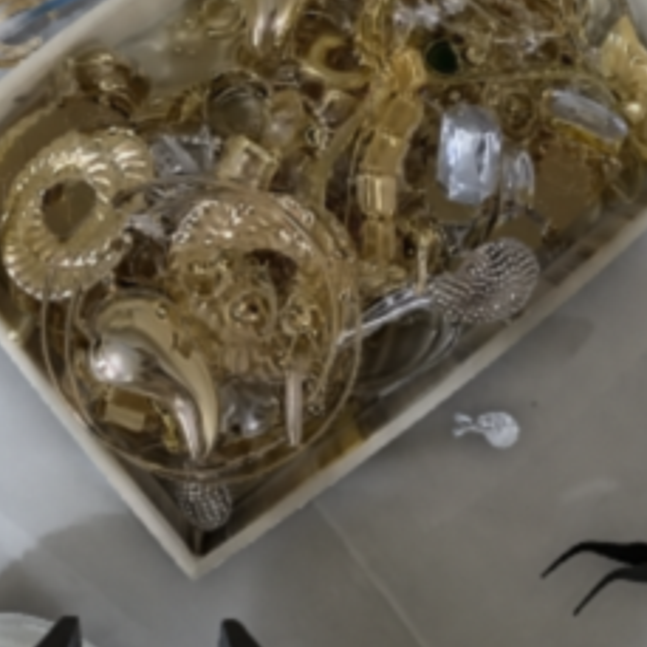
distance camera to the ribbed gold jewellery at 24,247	12.4 cm
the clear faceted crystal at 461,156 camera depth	13.9 cm
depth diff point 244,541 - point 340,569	-2.5 cm
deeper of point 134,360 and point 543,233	Point 543,233
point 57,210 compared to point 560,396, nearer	Point 57,210
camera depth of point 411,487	15.8 cm
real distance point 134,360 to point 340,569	8.5 cm
